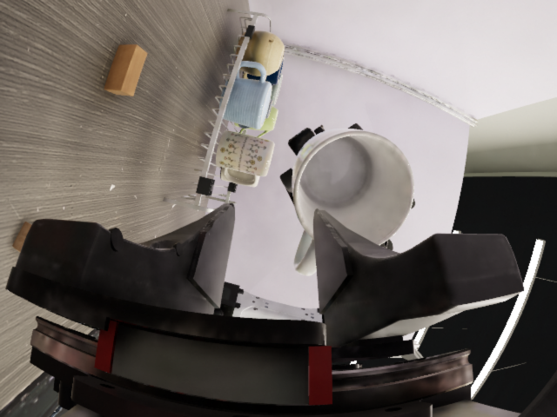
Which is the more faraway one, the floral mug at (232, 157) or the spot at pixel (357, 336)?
floral mug at (232, 157)
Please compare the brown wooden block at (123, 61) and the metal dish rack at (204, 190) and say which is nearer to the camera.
brown wooden block
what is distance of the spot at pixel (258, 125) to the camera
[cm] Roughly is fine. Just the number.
48
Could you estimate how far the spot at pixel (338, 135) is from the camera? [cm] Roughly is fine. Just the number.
15
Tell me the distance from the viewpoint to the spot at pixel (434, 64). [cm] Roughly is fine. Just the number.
59
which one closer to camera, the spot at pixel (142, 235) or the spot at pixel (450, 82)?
spot at pixel (142, 235)
